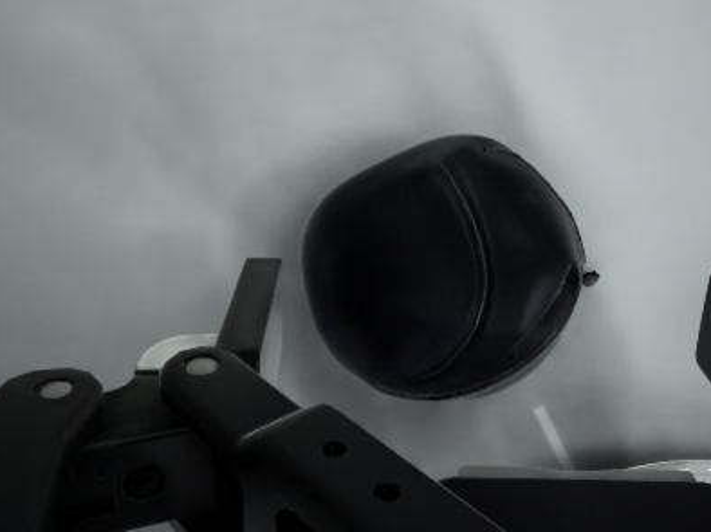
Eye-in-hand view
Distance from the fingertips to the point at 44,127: ten centimetres.
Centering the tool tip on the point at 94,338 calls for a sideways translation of nine centimetres left.
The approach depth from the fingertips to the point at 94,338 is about two centimetres.
